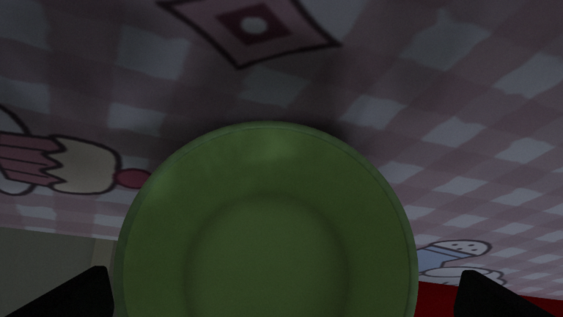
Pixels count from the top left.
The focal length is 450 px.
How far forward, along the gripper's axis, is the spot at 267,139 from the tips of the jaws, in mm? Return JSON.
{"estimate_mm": 16}
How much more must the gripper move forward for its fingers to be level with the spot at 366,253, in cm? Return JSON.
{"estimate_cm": 1.1}
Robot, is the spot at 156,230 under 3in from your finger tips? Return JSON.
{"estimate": true}
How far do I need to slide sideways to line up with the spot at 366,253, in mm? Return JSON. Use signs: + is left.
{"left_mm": -22}
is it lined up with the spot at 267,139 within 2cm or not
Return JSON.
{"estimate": false}
